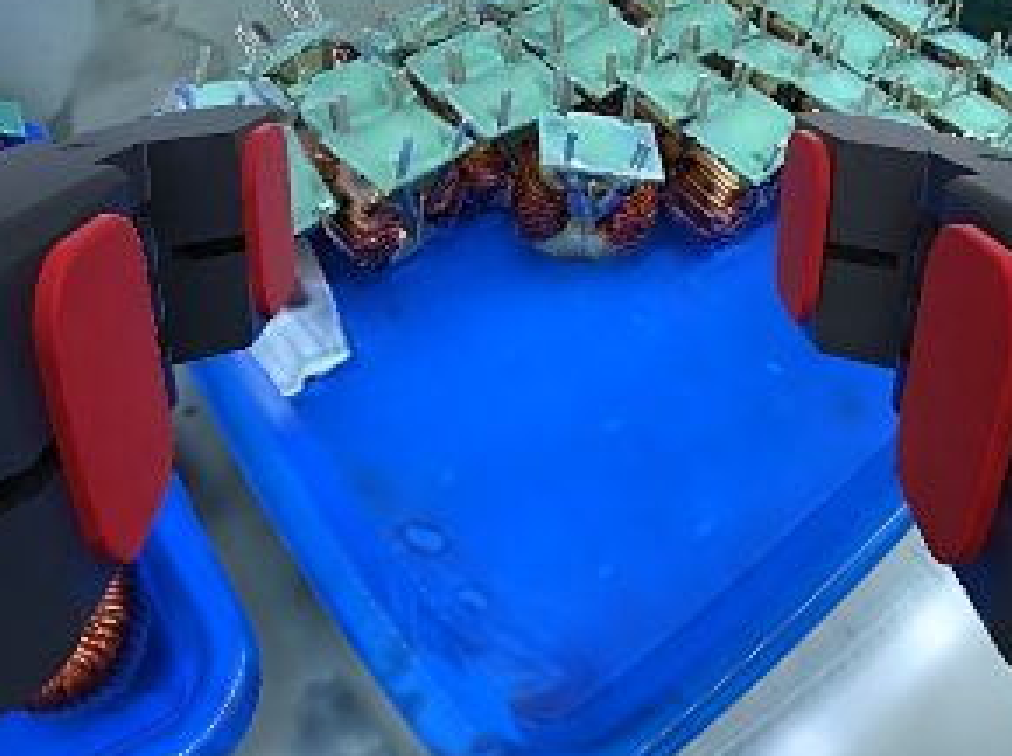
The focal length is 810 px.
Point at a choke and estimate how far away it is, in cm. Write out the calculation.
Position in the image: (404, 201)
Opposite edges: (399, 70), (399, 261)
Span in the image = 261 - 70 = 191 px
Physical span ≈ 5.5 cm
Distance from the camera = focal length × physical span / span in the image = 810 × 5.5 / 191 = 23.3 cm
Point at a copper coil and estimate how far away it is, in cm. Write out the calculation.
Position in the image: (604, 180)
Opposite edges: (578, 261), (596, 115)
Span in the image = √((596 - 578)² + (261 - 115)²) = 147 px
Physical span ≈ 4.5 cm
Distance from the camera = focal length × physical span / span in the image = 810 × 4.5 / 147 = 24.8 cm
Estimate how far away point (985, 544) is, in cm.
7.2
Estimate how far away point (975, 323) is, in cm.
7.4
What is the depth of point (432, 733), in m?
0.134
